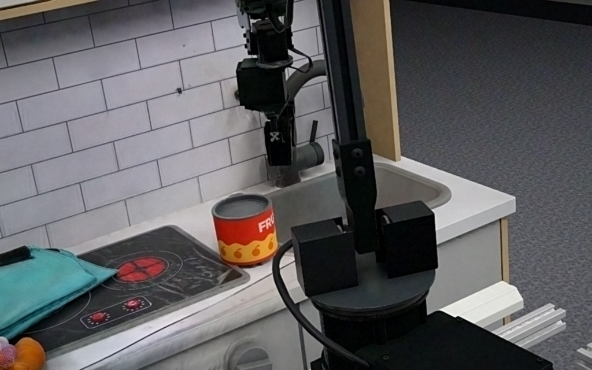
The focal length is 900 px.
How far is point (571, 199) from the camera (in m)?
2.575
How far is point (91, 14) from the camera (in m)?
1.006
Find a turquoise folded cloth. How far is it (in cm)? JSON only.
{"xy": [40, 270], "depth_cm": 94.5}
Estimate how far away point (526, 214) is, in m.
2.515
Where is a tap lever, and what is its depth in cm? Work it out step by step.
Pixel: (314, 126)
Endpoints: (312, 127), (319, 165)
Apparent size = sqrt((319 - 312)**2 + (165 - 127)**2) = 39 px
Actual size ~ 5.1 cm
Distance = focal length * actual size / apparent size = 900 * 5.1 / 39 = 117.7 cm
